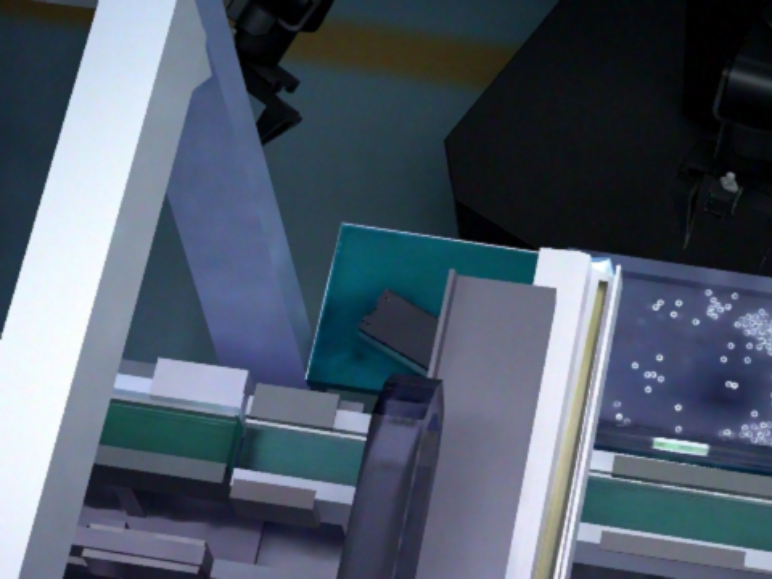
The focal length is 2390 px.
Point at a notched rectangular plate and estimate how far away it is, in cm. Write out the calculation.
Pixel: (407, 333)
Edge pixels: (391, 350), (417, 305)
Size in the image = √((417 - 391)² + (350 - 305)²) = 52 px
Actual size ≈ 5.4 cm
Distance from the camera = focal length · actual size / size in the image = 2390 · 5.4 / 52 = 248.2 cm
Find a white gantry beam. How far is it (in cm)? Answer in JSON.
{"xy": [528, 542], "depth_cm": 193.2}
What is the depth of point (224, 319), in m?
2.29
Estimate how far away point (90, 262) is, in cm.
160.9
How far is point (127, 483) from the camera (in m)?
2.34
